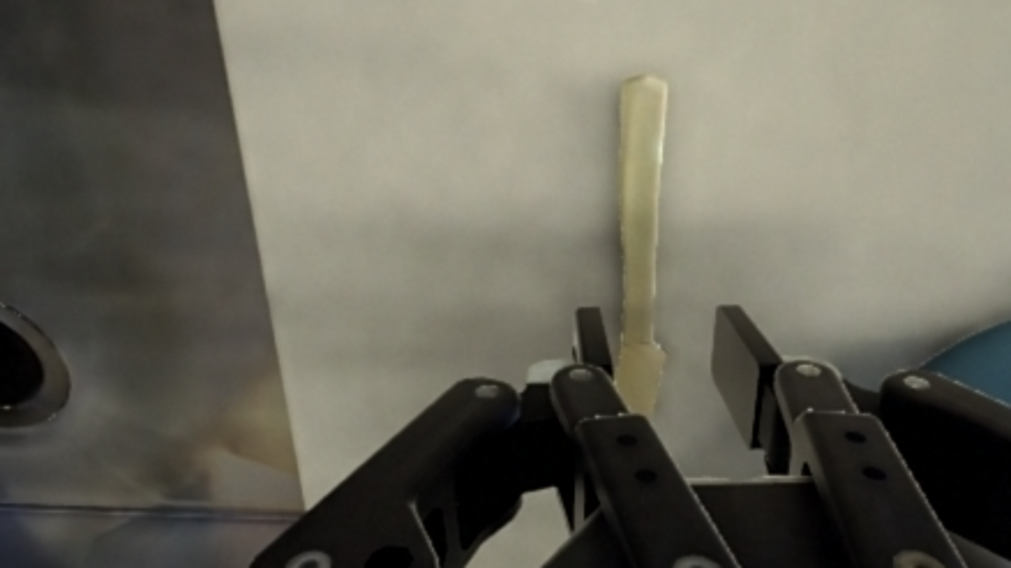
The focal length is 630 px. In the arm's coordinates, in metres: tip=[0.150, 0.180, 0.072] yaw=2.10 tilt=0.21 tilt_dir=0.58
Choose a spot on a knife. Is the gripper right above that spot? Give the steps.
Knife: pixel (645, 165)
Where the gripper would land: (641, 294)
Gap right in the picture ≈ -0.002 m
Gap up in the picture ≈ 0.042 m
Picture right, in the arm's axes = (cos(yaw), sin(yaw)) = (cos(2.10), sin(2.10)) = (-0.505, 0.863)
Picture up, in the arm's axes = (-sin(yaw), cos(yaw)) = (-0.863, -0.505)
Move = gap right × picture right + gap up × picture up = -0.002 × (-0.505, 0.863) + 0.042 × (-0.863, -0.505) = (-0.035, -0.023) m
Target = tip + move = (0.150, 0.180) + (-0.035, -0.023) = (0.115, 0.157) m
Distance to move = √((-0.035)² + (-0.023)²) = 0.042 m
Lined up (within 0.02 m)? 0.042 ≥ 0.02, so no
